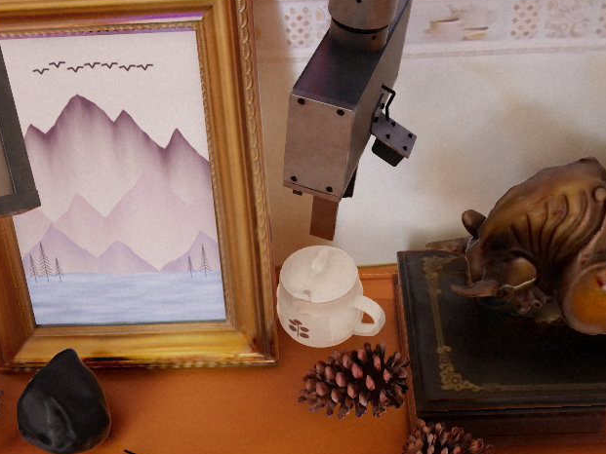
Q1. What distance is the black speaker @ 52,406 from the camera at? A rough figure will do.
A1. About 75 centimetres.

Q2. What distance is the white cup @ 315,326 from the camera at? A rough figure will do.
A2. About 81 centimetres.

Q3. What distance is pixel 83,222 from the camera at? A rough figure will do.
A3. About 78 centimetres.

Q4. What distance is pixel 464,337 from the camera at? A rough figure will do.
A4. About 77 centimetres.

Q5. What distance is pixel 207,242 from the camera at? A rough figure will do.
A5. About 79 centimetres.

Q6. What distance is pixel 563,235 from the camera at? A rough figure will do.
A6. About 68 centimetres.

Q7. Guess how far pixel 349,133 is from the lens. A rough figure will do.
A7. About 54 centimetres.

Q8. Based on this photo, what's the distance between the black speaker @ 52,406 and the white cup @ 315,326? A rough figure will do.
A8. About 25 centimetres.

